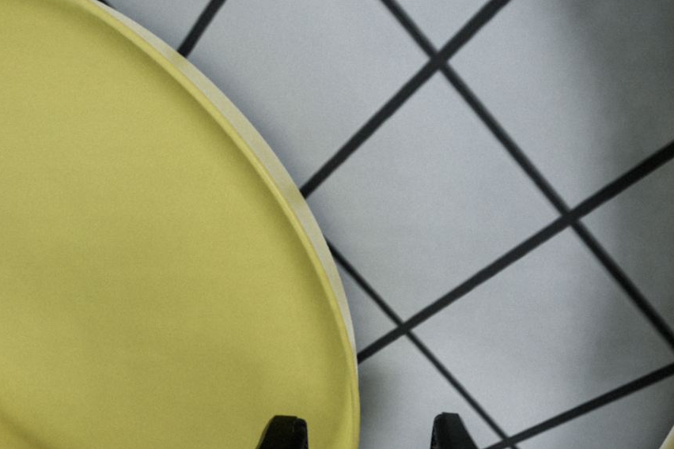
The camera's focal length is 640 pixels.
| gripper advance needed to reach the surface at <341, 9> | 3.4 cm. |
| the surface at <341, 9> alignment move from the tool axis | Left 0.5 cm, then up 7.9 cm. |
